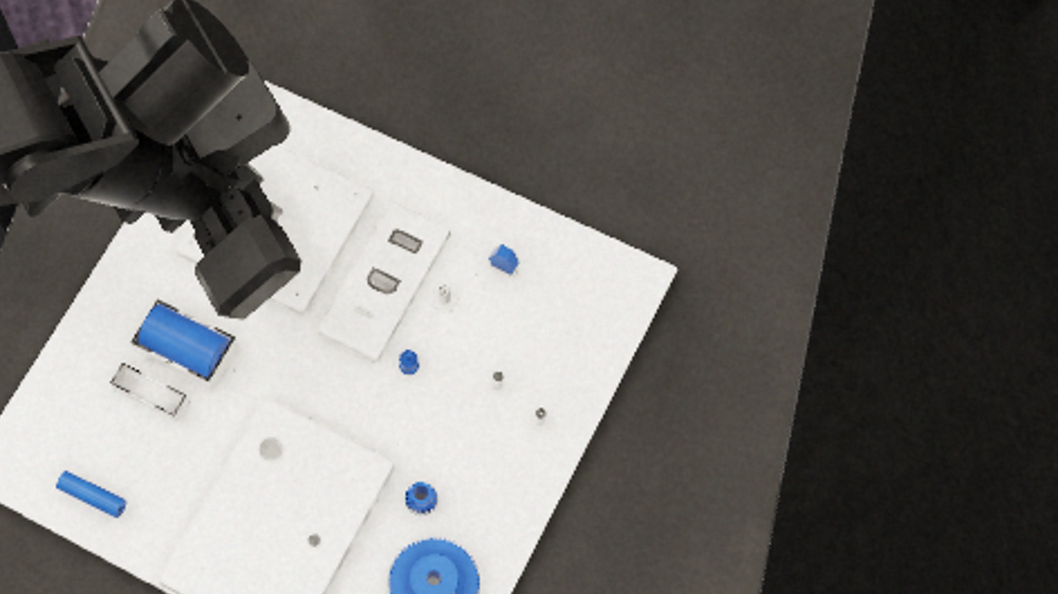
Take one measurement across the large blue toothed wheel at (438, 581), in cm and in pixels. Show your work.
Physical size ≈ 6.3 cm
Opposite edges: (387, 591), (479, 575)
Size in the image = √((479 − 387)² + (591 − 575)²) = 93 px
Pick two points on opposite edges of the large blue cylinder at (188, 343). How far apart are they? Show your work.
Physical size ≈ 6.0 cm
Opposite edges: (143, 321), (219, 358)
Size in the image = √((219 − 143)² + (358 − 321)²) = 85 px
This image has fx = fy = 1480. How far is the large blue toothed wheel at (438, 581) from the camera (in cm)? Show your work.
Depth = focal length × physical size ÷ size in the image = 1480 × 6.3 ÷ 93 = 100.3 cm
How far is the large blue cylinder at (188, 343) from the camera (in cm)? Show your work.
Depth = focal length × physical size ÷ size in the image = 1480 × 6.0 ÷ 85 = 104.5 cm
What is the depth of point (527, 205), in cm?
110.5
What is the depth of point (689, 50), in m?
1.15
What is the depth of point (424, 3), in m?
1.18
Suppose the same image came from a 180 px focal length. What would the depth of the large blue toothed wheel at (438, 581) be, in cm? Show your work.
Depth = focal length × physical size ÷ size in the image = 180 × 6.3 ÷ 93 = 12.2 cm
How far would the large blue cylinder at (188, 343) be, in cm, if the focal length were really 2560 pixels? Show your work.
Depth = focal length × physical size ÷ size in the image = 2560 × 6.0 ÷ 85 = 180.7 cm
